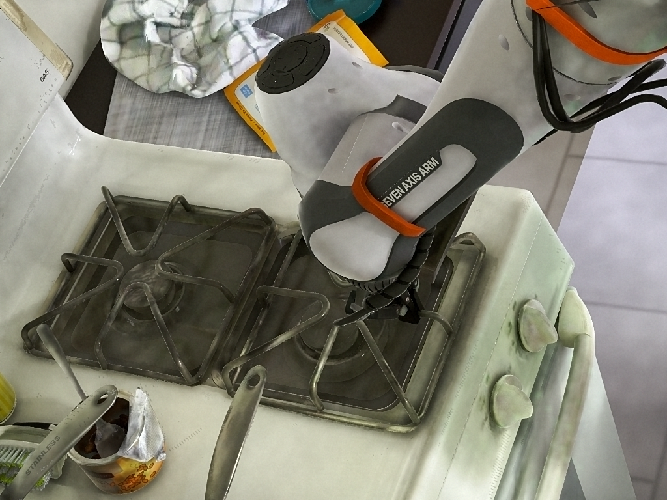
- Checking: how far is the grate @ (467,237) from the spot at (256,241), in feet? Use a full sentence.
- From the grate @ (467,237) to the spot at (256,241) it is 0.9 feet.
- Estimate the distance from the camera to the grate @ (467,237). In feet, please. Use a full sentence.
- The distance from the camera to the grate @ (467,237) is 5.1 feet.
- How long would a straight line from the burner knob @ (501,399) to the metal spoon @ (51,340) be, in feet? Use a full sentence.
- A string stretched from the burner knob @ (501,399) to the metal spoon @ (51,340) would measure 1.5 feet.
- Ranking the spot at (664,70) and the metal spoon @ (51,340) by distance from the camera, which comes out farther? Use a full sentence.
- Of the spot at (664,70) and the metal spoon @ (51,340), the one with the larger depth is the spot at (664,70).
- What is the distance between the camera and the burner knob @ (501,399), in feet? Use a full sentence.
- In camera coordinates, the burner knob @ (501,399) has a depth of 5.1 feet.
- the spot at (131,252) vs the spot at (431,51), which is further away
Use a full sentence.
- Of the spot at (131,252) and the spot at (431,51), the one sitting further away is the spot at (431,51).
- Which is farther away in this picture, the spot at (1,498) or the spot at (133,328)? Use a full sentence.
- Between the spot at (133,328) and the spot at (1,498), the one that lies farther from the camera is the spot at (133,328).
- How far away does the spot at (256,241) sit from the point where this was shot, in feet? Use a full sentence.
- From the lens, the spot at (256,241) is about 5.6 feet away.
